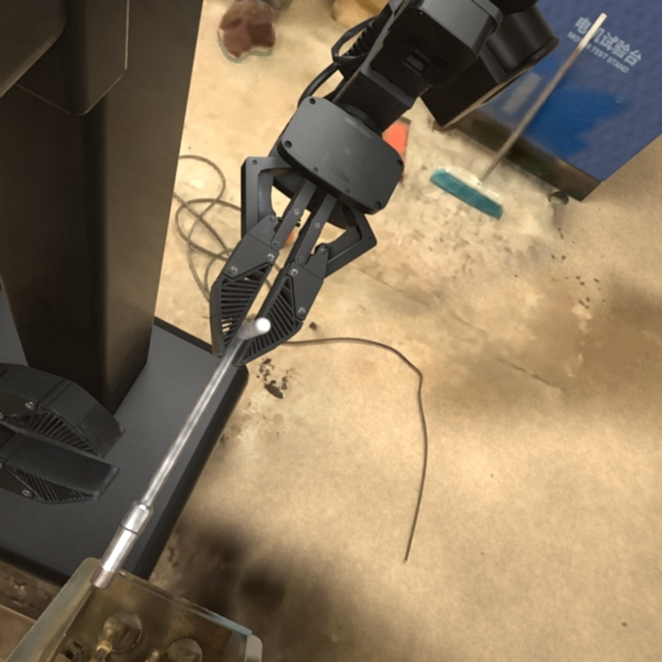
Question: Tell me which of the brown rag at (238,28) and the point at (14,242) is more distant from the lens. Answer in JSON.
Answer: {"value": "brown rag at (238,28)"}

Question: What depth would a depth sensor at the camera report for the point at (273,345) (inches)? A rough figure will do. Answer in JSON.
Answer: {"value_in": 14}

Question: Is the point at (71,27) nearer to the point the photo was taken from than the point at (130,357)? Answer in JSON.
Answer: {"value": true}

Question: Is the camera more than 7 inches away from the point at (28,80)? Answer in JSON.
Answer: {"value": true}

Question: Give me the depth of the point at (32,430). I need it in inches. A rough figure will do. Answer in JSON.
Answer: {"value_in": 13}

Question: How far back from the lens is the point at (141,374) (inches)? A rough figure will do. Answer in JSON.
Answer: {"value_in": 48}

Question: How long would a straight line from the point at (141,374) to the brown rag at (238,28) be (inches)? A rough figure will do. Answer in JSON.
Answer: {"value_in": 54}

